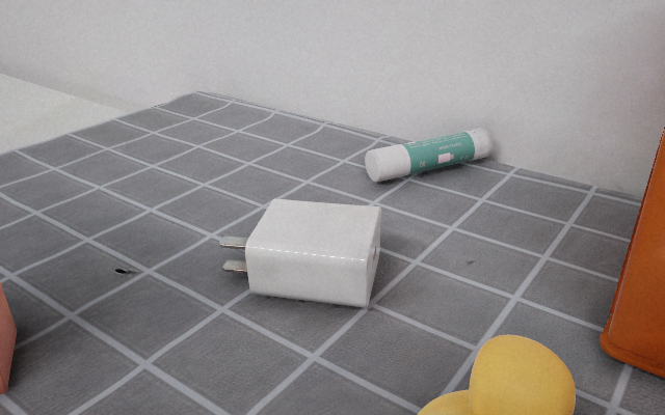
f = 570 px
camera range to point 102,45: 589 mm
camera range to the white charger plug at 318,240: 228 mm
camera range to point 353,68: 417 mm
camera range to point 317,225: 239 mm
